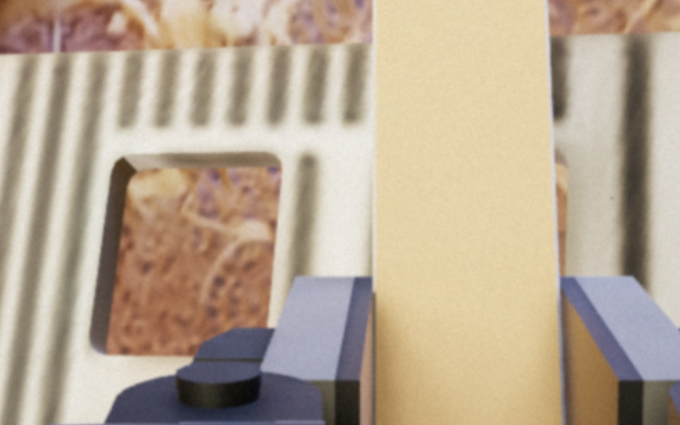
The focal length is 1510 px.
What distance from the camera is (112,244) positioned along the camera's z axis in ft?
1.03

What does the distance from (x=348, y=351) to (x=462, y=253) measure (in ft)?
0.08

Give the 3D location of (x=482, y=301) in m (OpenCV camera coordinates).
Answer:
(0.012, 0.007, 0.122)

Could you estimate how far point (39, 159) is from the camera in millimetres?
319

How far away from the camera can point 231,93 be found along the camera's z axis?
31.2 cm

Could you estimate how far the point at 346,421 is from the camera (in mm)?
96

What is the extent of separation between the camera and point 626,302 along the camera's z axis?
0.12 metres

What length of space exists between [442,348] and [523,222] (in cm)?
1.3

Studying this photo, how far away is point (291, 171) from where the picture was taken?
0.30 m

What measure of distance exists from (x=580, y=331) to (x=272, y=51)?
20.7cm

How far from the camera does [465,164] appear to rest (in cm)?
12.6

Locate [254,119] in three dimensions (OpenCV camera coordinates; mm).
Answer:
(-17, -19, 309)

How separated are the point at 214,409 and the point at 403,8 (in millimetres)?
55

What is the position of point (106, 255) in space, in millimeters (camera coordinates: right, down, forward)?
(-48, 9, 311)

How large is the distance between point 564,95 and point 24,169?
0.11 metres

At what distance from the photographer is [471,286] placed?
12.3 cm

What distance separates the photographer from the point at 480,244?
12.4 centimetres
